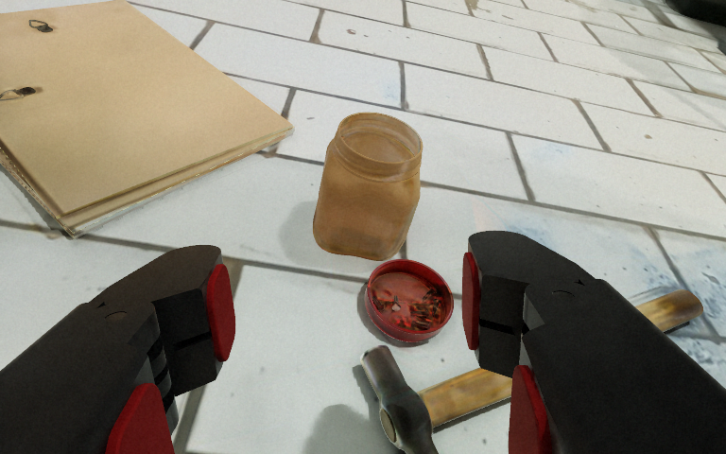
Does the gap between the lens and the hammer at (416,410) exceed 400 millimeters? nope
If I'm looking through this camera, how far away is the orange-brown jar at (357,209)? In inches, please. Approximately 11.6 inches.
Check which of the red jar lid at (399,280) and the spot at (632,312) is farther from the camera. That would be the red jar lid at (399,280).
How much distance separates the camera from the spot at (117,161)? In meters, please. Approximately 0.342 meters.
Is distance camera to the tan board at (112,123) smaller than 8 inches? nope
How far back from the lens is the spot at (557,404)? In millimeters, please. 85 millimeters.
